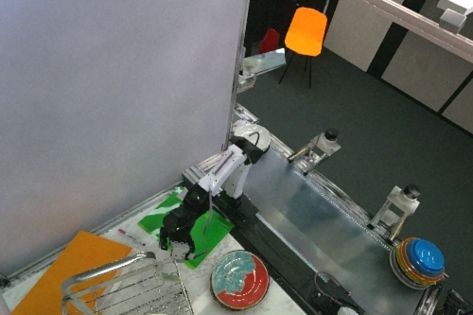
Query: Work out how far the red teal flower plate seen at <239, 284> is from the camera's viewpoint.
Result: 105 cm
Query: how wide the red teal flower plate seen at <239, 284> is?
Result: 22 cm
